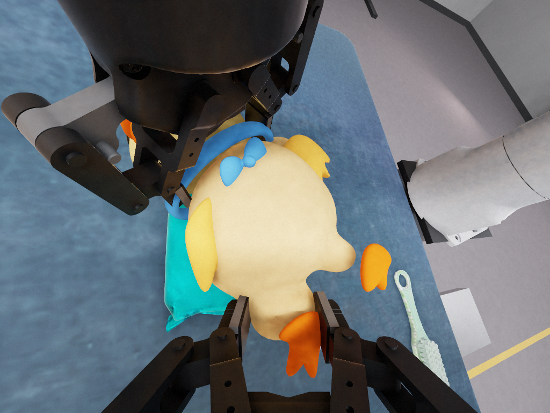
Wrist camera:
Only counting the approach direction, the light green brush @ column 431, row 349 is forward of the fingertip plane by five inches.
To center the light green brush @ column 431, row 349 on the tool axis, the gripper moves eight inches to the right and six inches down.
